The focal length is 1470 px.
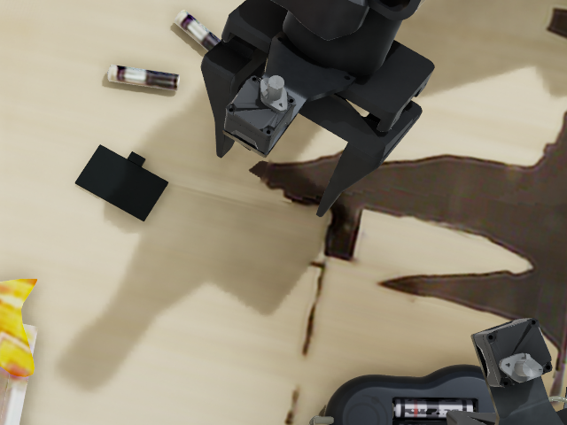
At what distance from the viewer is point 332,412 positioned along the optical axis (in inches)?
32.32

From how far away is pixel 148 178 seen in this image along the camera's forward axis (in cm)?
88.5

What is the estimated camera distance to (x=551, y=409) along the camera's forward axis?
2.201 feet

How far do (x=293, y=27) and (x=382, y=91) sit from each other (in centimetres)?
5.6

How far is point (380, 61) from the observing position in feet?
2.51

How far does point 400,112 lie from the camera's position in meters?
0.76

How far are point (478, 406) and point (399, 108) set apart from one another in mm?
183

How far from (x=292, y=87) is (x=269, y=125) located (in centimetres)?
4.3

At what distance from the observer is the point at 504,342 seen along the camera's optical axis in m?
0.65

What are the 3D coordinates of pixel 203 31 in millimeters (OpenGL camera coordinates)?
(-49, 112, -906)

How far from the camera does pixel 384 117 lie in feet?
2.45

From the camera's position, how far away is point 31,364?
0.84 m

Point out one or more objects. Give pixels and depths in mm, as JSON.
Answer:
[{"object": "silver black battery", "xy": [401, 407], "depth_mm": 819}, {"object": "black battery cover", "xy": [103, 168], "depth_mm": 886}]

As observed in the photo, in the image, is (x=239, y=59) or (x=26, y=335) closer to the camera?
(x=239, y=59)

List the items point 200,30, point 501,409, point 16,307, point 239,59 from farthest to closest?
1. point 200,30
2. point 16,307
3. point 239,59
4. point 501,409

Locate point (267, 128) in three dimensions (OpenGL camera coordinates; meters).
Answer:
(-0.007, 0.040, -0.693)

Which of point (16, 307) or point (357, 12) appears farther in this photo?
point (16, 307)

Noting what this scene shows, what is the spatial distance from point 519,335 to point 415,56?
20.3cm
